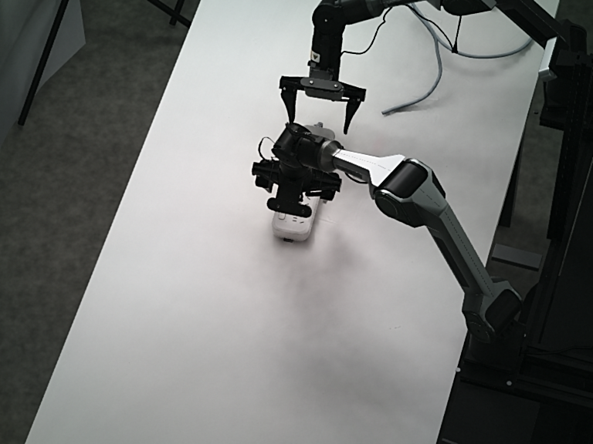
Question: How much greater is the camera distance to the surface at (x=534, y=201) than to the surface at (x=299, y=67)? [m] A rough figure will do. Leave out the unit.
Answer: 0.7

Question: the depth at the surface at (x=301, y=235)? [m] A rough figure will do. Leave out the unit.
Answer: 4.0

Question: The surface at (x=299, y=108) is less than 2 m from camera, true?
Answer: no

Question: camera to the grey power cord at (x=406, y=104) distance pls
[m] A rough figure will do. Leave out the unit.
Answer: 4.2

